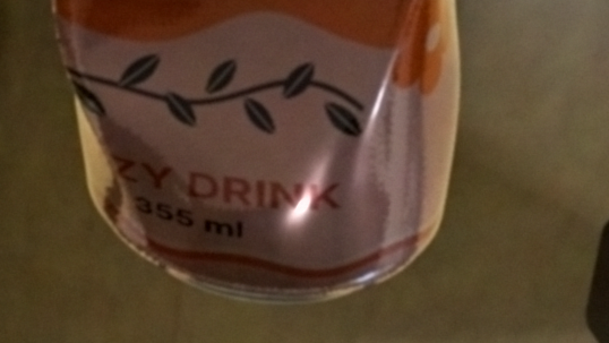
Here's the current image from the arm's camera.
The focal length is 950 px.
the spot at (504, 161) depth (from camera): 0.217 m.
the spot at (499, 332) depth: 0.255 m.
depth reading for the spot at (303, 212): 0.142 m.
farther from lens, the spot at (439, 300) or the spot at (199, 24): The spot at (439, 300).
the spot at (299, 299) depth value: 0.162 m.
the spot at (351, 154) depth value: 0.138 m.
